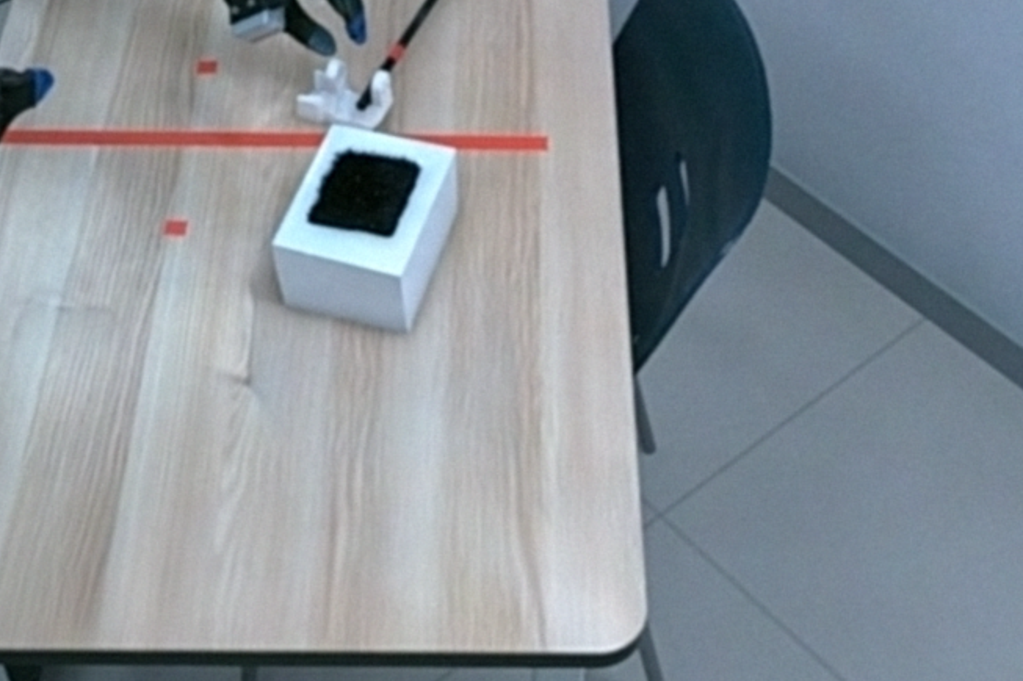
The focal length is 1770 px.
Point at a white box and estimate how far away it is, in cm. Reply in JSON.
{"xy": [309, 262], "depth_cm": 145.2}
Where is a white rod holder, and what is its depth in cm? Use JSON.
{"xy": [342, 104], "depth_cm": 165.7}
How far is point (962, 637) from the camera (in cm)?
210.8
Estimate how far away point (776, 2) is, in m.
2.403
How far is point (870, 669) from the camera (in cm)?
207.9
